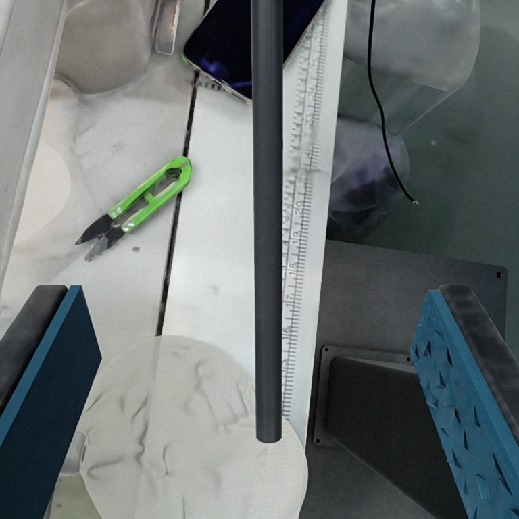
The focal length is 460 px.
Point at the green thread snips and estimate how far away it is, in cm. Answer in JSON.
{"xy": [165, 195], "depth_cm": 35.7}
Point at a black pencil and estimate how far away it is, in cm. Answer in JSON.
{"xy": [270, 169], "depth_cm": 10.6}
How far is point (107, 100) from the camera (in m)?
0.365
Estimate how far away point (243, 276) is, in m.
0.365
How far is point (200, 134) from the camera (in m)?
0.374
